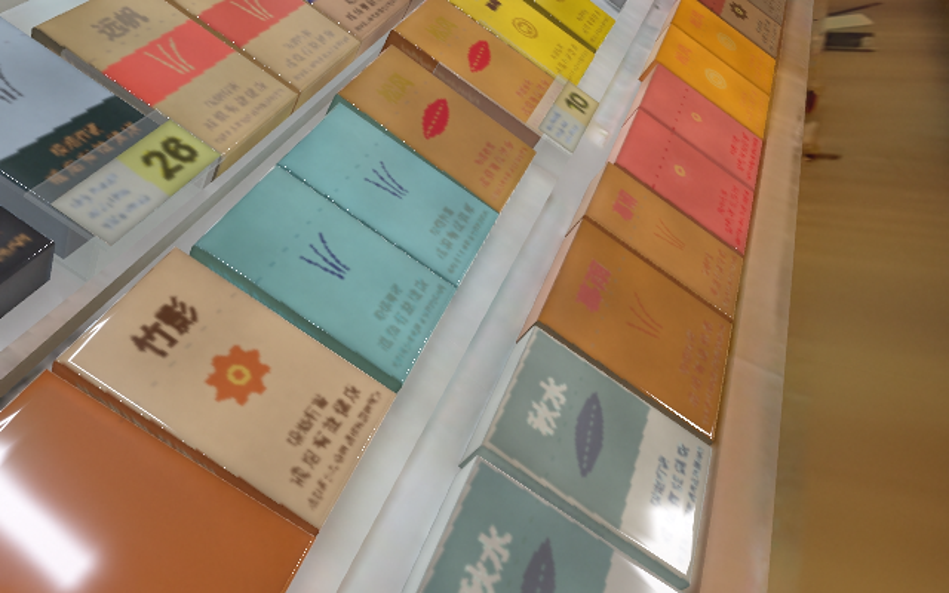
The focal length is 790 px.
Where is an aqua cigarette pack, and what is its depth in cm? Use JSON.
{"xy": [380, 177], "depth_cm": 31.1}
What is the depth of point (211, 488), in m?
0.209
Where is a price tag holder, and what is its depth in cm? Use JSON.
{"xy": [100, 227], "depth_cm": 23.2}
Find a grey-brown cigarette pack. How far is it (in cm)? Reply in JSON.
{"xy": [767, 31], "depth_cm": 62.7}
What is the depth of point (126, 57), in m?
0.282
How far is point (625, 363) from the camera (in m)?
0.319
